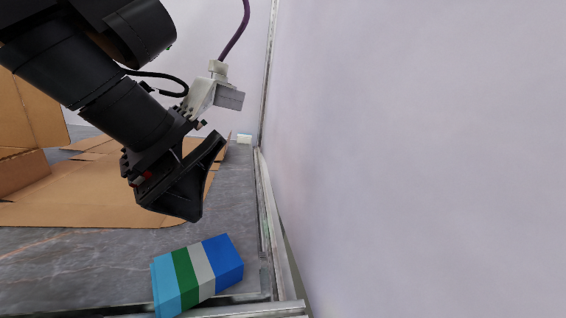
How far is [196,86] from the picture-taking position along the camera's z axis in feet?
0.740

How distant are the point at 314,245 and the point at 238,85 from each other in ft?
2.449

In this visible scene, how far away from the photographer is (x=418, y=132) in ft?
0.413

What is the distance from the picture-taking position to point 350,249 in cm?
20.0

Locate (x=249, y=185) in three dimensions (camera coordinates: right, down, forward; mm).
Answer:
(-91, 73, 505)

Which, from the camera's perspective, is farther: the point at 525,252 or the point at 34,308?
the point at 34,308

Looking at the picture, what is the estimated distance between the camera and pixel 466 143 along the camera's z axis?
98 millimetres

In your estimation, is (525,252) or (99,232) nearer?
(525,252)

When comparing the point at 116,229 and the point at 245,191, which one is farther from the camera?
the point at 245,191

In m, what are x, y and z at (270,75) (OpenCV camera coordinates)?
(-0.055, -0.357, 0.797)

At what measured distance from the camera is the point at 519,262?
0.077m

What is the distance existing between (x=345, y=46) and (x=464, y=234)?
0.214 m

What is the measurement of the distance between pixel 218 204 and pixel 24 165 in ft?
1.221

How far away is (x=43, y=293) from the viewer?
0.214 meters

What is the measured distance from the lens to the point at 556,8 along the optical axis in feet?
0.233

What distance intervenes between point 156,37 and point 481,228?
11.03 inches

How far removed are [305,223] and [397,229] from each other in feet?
0.691

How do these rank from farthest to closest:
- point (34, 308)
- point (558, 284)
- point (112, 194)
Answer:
1. point (112, 194)
2. point (34, 308)
3. point (558, 284)

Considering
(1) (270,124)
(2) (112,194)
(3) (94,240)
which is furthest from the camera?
(1) (270,124)

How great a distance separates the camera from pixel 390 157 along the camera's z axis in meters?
0.149

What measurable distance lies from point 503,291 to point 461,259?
0.057 ft

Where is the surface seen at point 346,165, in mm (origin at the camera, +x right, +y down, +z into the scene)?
(72, 7, 213)

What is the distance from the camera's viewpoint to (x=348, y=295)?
20.0 cm
